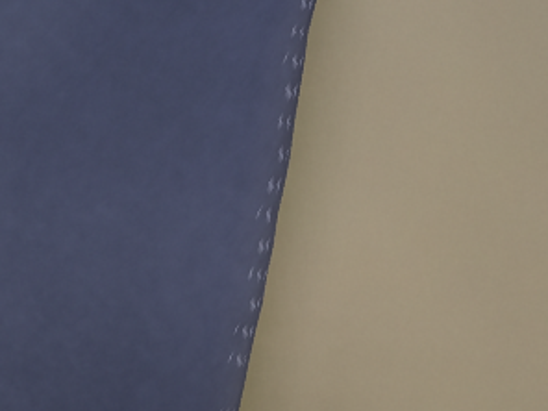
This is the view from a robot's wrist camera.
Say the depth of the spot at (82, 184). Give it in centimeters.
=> around 19.5 centimeters
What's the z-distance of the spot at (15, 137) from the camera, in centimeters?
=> around 19.7 centimeters
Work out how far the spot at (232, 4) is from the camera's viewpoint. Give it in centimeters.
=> around 19.3 centimeters
